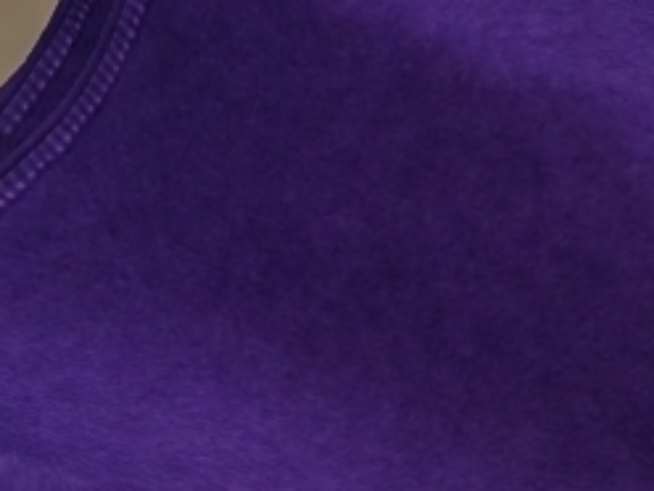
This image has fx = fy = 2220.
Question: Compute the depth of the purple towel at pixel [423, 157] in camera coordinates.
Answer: The depth is 319 mm.

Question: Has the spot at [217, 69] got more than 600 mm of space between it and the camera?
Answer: No

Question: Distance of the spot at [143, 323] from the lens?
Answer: 340 mm from the camera.

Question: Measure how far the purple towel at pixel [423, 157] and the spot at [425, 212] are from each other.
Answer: Around 8 mm, point to point.

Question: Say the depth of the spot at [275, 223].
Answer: Looks like 331 mm.

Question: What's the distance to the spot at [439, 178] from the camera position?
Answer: Depth: 319 mm.

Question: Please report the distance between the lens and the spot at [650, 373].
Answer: 308 mm, roughly.

